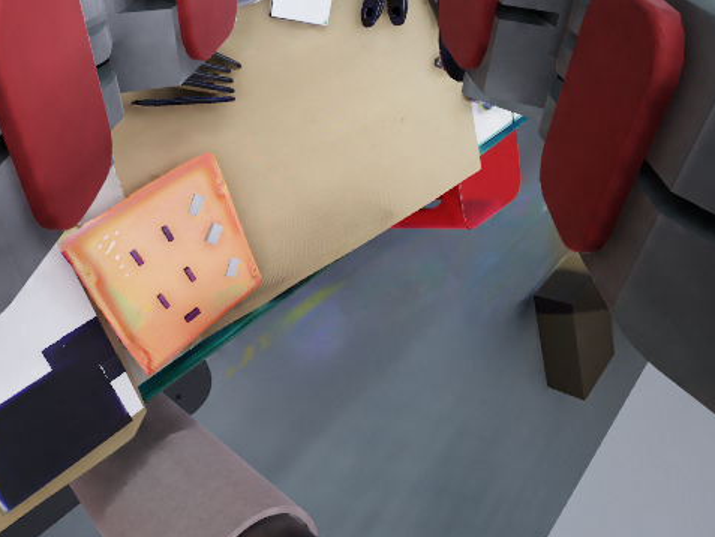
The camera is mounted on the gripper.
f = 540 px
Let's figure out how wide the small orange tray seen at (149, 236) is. ~147 mm.
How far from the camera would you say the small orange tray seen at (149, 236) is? ~470 mm.
